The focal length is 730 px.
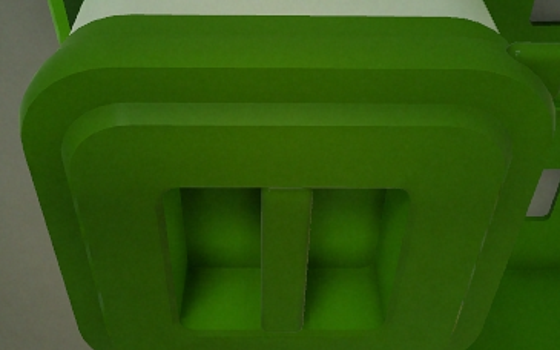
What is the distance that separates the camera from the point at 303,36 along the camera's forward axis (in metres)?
0.092

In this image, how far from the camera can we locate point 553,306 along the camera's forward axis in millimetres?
241

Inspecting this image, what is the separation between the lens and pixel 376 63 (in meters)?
0.088

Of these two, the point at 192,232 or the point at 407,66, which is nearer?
the point at 407,66

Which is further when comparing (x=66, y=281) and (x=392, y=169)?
(x=66, y=281)

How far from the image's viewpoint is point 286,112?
9.1 centimetres

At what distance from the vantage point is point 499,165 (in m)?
0.096

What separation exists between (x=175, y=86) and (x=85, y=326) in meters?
0.056

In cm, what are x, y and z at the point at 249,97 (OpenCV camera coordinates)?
(-0.4, -1.0, 9.0)

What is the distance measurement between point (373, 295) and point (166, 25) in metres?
0.060

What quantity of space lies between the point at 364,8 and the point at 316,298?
0.052 metres

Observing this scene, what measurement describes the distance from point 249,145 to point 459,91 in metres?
0.027

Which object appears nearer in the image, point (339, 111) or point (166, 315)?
point (339, 111)

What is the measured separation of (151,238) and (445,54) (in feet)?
0.157

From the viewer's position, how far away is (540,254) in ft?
0.802

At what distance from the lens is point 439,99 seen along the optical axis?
91mm

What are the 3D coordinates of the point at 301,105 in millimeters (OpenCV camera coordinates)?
(3, -9, 91)

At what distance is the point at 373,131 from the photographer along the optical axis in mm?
91

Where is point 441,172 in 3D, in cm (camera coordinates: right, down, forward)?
(2.1, 0.0, 9.6)

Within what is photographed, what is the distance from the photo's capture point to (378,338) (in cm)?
12.4
